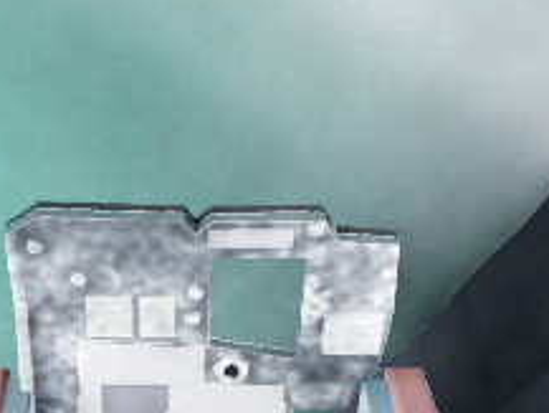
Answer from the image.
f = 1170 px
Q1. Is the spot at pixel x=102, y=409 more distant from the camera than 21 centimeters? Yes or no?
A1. No

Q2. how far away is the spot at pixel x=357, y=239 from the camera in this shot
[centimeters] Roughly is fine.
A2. Estimated at 13 centimeters.

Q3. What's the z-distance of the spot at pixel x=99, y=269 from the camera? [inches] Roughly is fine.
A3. Close to 5 inches.

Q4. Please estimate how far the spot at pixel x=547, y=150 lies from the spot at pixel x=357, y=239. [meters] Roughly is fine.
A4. Close to 0.10 meters.

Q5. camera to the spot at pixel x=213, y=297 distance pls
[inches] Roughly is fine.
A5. Close to 9 inches.

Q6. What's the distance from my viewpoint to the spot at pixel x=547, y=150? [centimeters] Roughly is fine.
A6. Depth: 22 centimeters.

